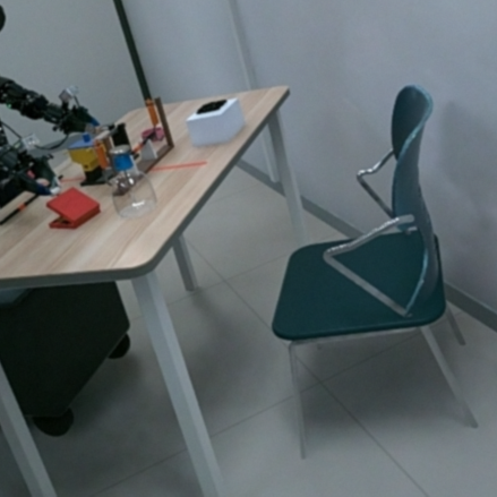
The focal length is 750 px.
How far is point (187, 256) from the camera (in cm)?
278.7
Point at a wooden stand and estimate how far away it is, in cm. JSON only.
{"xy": [150, 161], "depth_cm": 201.5}
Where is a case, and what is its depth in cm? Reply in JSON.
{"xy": [61, 205], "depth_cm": 171.1}
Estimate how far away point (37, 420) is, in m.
2.174
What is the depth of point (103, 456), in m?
2.050
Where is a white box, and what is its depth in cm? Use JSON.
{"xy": [223, 130], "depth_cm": 203.8}
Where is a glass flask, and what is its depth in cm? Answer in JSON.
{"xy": [138, 191], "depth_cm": 165.0}
